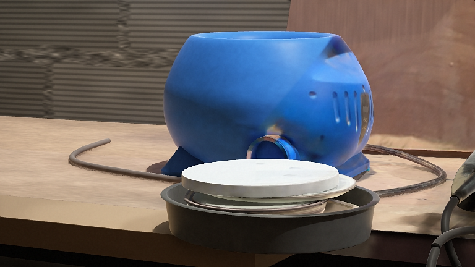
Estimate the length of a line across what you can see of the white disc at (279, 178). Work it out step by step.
Physical size ≈ 14.3 cm
Edges: (181, 178), (338, 178)
Size in the image = 338 - 181 = 157 px
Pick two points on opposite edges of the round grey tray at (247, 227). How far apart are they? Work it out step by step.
Physical size ≈ 18.5 cm
Edges: (168, 217), (372, 221)
Size in the image = sqrt((372 - 168)^2 + (221 - 217)^2) = 204 px
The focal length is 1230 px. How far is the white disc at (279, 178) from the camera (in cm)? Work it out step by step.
Depth = focal length * physical size / size in the image = 1230 * 14.3 / 157 = 112.0 cm
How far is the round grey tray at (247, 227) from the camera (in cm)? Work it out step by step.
Depth = focal length * physical size / size in the image = 1230 * 18.5 / 204 = 111.5 cm
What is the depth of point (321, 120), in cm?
133.1
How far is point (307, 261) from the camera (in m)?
1.372
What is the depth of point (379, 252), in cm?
115.1
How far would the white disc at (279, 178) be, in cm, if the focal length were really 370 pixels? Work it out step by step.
Depth = focal length * physical size / size in the image = 370 * 14.3 / 157 = 33.7 cm
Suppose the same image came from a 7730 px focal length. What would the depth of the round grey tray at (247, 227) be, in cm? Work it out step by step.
Depth = focal length * physical size / size in the image = 7730 * 18.5 / 204 = 701.0 cm
